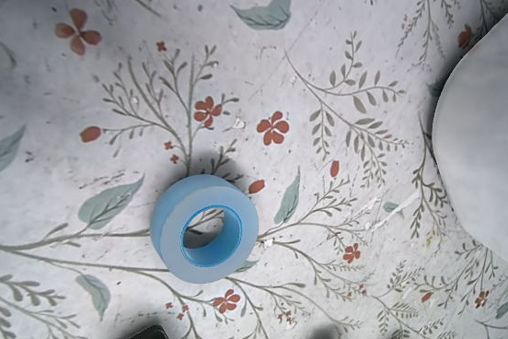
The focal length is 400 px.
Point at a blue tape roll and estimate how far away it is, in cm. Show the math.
Pixel: (229, 241)
Endpoints: (160, 257), (249, 197)
Size in pixels = √((249 − 160)² + (257 − 197)²) = 107 px
Real size ≈ 4.7 cm
Depth = focal length × real size / size in pixels = 400 × 4.7 / 107 = 17.6 cm
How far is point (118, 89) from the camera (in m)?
0.157
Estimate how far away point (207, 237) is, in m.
0.202
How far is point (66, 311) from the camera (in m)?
0.183
